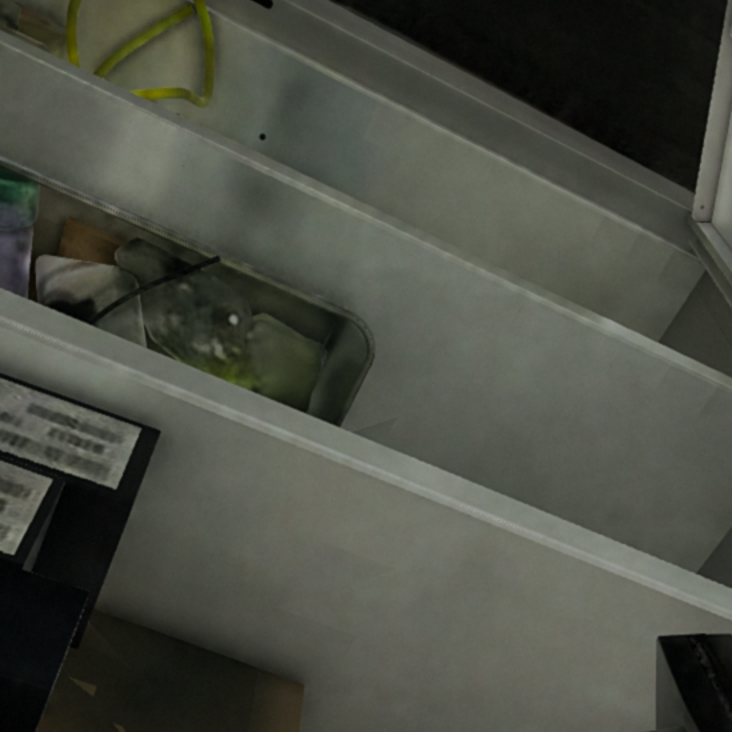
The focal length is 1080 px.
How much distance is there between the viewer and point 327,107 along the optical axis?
99.6 centimetres

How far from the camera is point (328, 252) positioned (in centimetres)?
72.5

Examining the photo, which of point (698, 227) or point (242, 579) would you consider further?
point (698, 227)

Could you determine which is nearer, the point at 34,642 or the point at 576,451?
the point at 34,642

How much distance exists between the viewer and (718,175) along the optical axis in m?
1.014

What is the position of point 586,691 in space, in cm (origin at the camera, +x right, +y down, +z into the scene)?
(10.4, 15.4, 49.3)

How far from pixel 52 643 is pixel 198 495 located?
0.136 metres

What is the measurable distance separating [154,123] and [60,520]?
14.27 inches

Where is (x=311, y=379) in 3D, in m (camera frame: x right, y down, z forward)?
(-0.036, 0.010, 0.728)

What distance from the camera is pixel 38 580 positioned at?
33.9 centimetres

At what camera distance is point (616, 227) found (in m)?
1.034

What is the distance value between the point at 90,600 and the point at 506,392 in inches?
16.42

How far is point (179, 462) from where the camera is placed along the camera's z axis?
0.443m

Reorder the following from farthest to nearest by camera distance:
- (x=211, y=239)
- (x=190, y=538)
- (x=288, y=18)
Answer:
(x=288, y=18)
(x=211, y=239)
(x=190, y=538)

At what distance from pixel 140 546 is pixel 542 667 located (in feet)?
0.620

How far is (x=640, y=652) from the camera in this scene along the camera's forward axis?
1.582ft

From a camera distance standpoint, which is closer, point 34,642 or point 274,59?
point 34,642

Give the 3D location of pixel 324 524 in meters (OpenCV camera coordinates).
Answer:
(-0.017, 0.067, 0.455)

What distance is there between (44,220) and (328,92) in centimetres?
35.3

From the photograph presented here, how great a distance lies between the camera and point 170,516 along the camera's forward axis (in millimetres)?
455

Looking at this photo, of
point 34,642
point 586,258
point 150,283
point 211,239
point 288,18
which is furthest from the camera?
point 586,258

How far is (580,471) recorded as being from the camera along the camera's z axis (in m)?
0.794

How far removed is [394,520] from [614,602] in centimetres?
10.8
